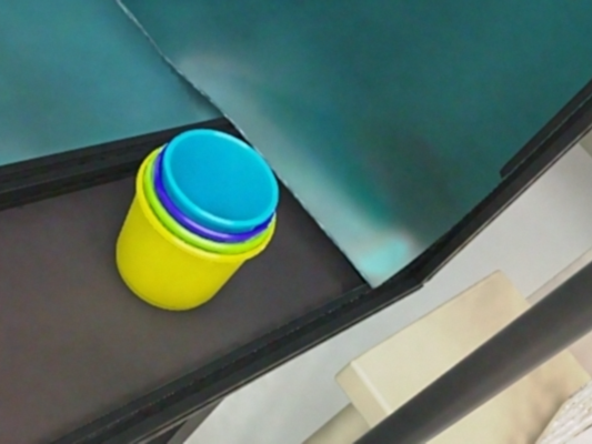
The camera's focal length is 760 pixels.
Quick one: depth of the blue cup at (220, 195)?
0.470 metres
Quick one: depth of the yellow cup at (156, 256)?
0.425 metres
Quick one: depth of the surface at (133, 347)?
0.435 metres
Quick one: depth of the surface at (151, 305)?
0.458 metres
Quick one: depth of the surface at (131, 73)?
0.574 metres
Quick one: depth of the surface at (320, 232)?
0.567 metres
